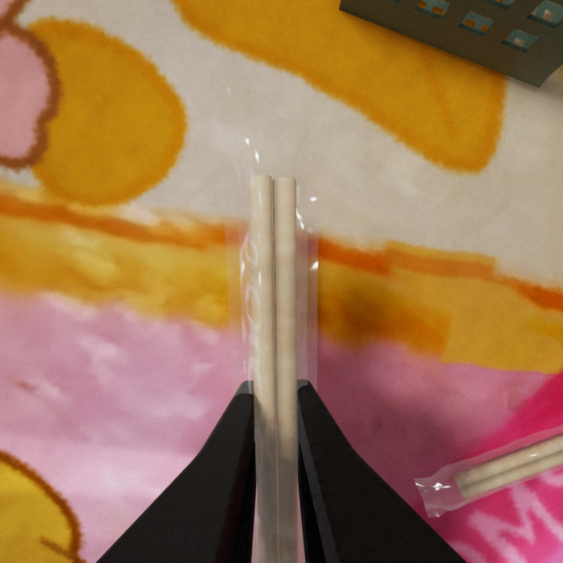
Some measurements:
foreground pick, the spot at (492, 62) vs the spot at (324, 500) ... spot at (324, 500)
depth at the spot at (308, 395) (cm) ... 10
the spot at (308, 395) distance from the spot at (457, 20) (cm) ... 13
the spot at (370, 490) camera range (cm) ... 6
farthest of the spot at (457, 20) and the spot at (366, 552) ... spot at (457, 20)
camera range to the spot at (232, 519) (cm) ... 6
